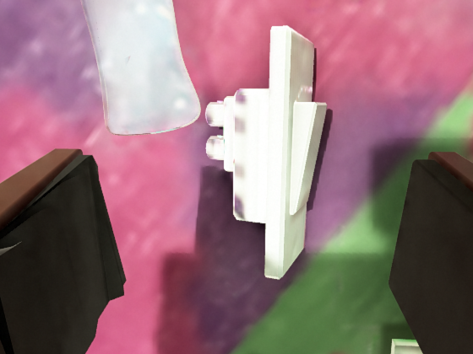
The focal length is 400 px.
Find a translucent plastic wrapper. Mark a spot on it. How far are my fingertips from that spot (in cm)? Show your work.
Where the fingertips would meet: pixel (256, 225), depth ≈ 6.9 cm
Translucent plastic wrapper: pixel (149, 56), depth ≈ 9.6 cm
Ahead = object depth - fingertip depth = 9.6 - 6.9 = 2.7 cm
Right of the fingertips ≈ -2.6 cm
Down from the fingertips ≈ -3.9 cm
Distance = √(ahead² + right² + down²) = √(2.7² + (-2.6)² + (-3.9)²) = 5.4 cm
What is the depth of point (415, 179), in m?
0.062
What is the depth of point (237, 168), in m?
0.093
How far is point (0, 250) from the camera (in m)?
0.038
